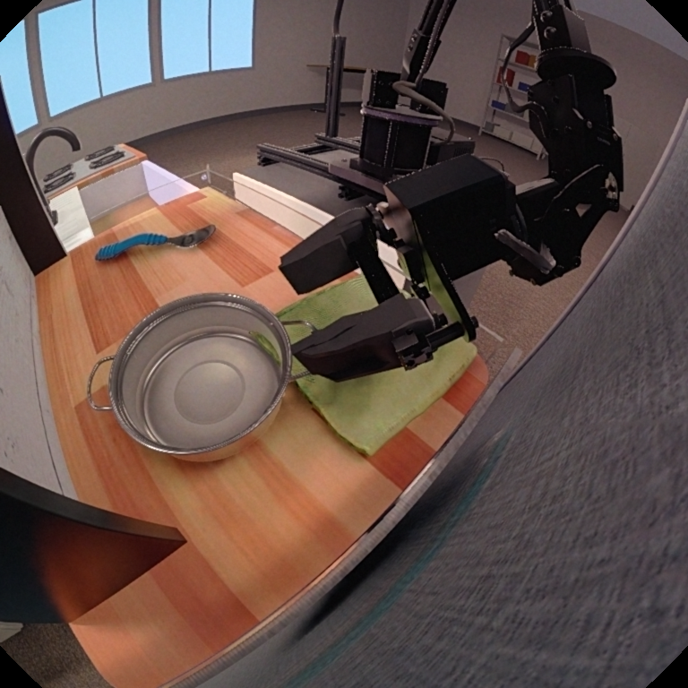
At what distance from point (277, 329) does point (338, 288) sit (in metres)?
0.063

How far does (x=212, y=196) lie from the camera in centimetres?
32.9

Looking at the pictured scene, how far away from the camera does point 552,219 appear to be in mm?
112

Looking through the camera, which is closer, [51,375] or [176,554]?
[176,554]

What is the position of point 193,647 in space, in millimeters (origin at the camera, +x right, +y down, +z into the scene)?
(-64, 130, 79)

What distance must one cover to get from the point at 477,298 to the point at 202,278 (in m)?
1.050

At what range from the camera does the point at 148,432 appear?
14.1cm

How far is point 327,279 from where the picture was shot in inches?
6.57

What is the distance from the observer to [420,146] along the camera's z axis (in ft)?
1.024

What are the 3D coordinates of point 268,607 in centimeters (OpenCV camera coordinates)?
(-3.2, 11.2, 9.8)

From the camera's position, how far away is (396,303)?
11.3 cm

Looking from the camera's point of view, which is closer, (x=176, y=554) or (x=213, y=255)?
(x=176, y=554)

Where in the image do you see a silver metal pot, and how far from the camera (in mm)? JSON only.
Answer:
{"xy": [217, 394], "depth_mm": 164}

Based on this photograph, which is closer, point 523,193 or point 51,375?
point 523,193

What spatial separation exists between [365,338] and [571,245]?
0.110 meters

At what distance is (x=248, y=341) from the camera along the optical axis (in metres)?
0.188

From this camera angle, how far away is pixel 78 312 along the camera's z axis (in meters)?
0.195

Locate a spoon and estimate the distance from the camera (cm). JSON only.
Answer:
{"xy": [111, 251], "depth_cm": 23.3}

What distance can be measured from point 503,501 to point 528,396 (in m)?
0.108
